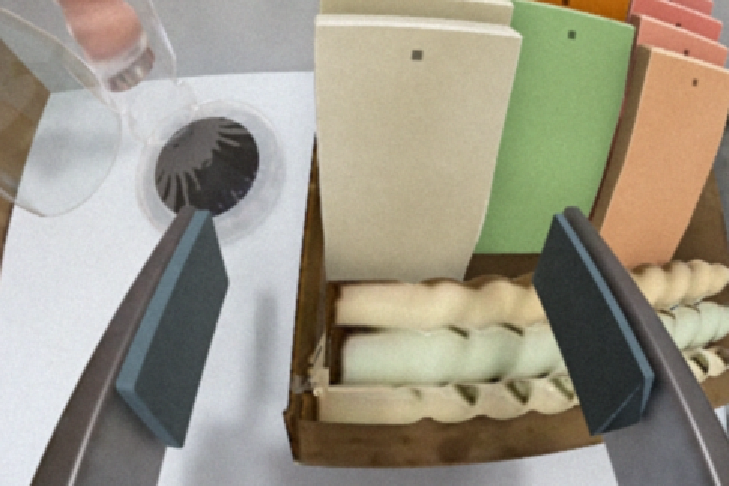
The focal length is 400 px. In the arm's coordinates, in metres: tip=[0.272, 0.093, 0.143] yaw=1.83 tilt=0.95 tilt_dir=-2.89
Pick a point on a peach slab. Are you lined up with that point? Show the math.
Peach slab: pixel (675, 172)
Going straight down, the gripper lands at: (373, 284)
Gap right in the image ≈ 0.114 m
Gap up in the image ≈ 0.031 m
Image right, in the arm's axes = (cos(yaw), sin(yaw)) = (cos(1.83), sin(1.83)) = (-0.256, 0.967)
Image up, in the arm's axes = (-sin(yaw), cos(yaw)) = (-0.967, -0.256)
Move = gap right × image right + gap up × image up = 0.114 × (-0.256, 0.967) + 0.031 × (-0.967, -0.256) = (-0.059, 0.102) m
New position = tip + move = (0.272, 0.093) + (-0.059, 0.102) = (0.213, 0.195) m
Length of the move = √((-0.059)² + 0.102²) = 0.118 m
Lined up (within 0.02 m)? 0.118 ≥ 0.02, so no
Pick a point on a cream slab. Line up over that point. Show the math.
Cream slab: pixel (406, 175)
Going straight down, the gripper lands at: (373, 284)
Gap right in the image ≈ 0.009 m
Gap up in the image ≈ 0.026 m
Image right, in the arm's axes = (cos(yaw), sin(yaw)) = (cos(1.83), sin(1.83)) = (-0.256, 0.967)
Image up, in the arm's axes = (-sin(yaw), cos(yaw)) = (-0.967, -0.256)
Move = gap right × image right + gap up × image up = 0.009 × (-0.256, 0.967) + 0.026 × (-0.967, -0.256) = (-0.027, 0.002) m
New position = tip + move = (0.272, 0.093) + (-0.027, 0.002) = (0.245, 0.095) m
Length of the move = √((-0.027)² + 0.002²) = 0.027 m
Lined up before the move (within 0.02 m)? 0.027 ≥ 0.02, so no
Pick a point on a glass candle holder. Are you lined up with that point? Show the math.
Glass candle holder: pixel (230, 184)
Going straight down, the gripper lands at: (373, 284)
Gap right in the image ≈ -0.059 m
Gap up in the image ≈ 0.046 m
Image right, in the arm's axes = (cos(yaw), sin(yaw)) = (cos(1.83), sin(1.83)) = (-0.256, 0.967)
Image up, in the arm's axes = (-sin(yaw), cos(yaw)) = (-0.967, -0.256)
Move = gap right × image right + gap up × image up = -0.059 × (-0.256, 0.967) + 0.046 × (-0.967, -0.256) = (-0.029, -0.069) m
New position = tip + move = (0.272, 0.093) + (-0.029, -0.069) = (0.243, 0.024) m
Length of the move = √((-0.029)² + (-0.069)²) = 0.075 m
Lined up (within 0.02 m)? 0.075 ≥ 0.02, so no
